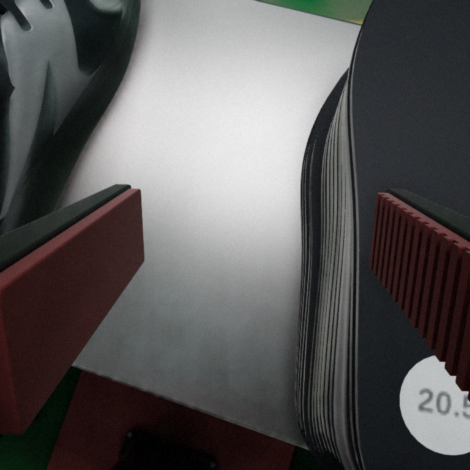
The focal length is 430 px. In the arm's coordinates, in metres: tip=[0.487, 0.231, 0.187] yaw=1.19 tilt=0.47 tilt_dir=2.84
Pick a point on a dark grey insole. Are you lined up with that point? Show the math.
Dark grey insole: pixel (353, 200)
Spot straight below the gripper: (259, 266)
Error right in the picture ≈ 0.034 m
Error up in the picture ≈ 0.015 m
Picture right, in the arm's axes = (cos(yaw), sin(yaw)) = (cos(1.19), sin(1.19)) = (0.372, 0.928)
Picture up, in the arm's axes = (-sin(yaw), cos(yaw)) = (-0.928, 0.372)
Move = error right × picture right + error up × picture up = 0.034 × (0.372, 0.928) + 0.015 × (-0.928, 0.372) = (-0.001, 0.037) m
New position = tip + move = (0.487, 0.231) + (-0.001, 0.037) = (0.486, 0.268) m
Length of the move = √((-0.001)² + 0.037²) = 0.037 m
Lined up (within 0.02 m)? 0.037 ≥ 0.02, so no
